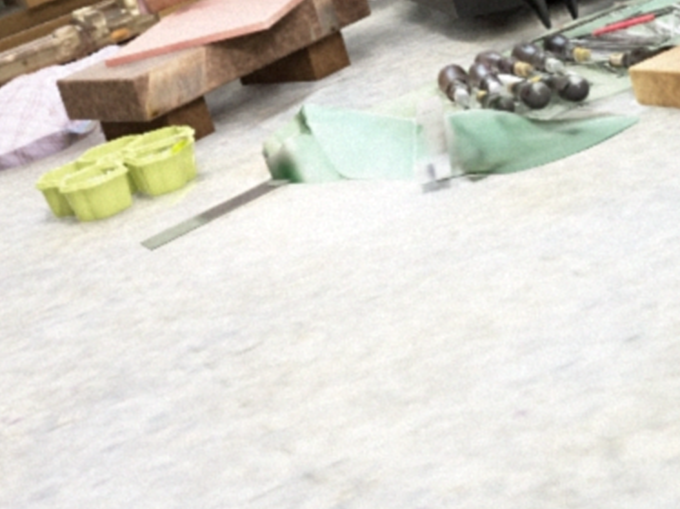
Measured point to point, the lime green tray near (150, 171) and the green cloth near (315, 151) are 0.9 ft apart.
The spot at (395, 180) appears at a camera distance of 6.3 ft.
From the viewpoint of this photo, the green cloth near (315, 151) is 6.7 ft away.
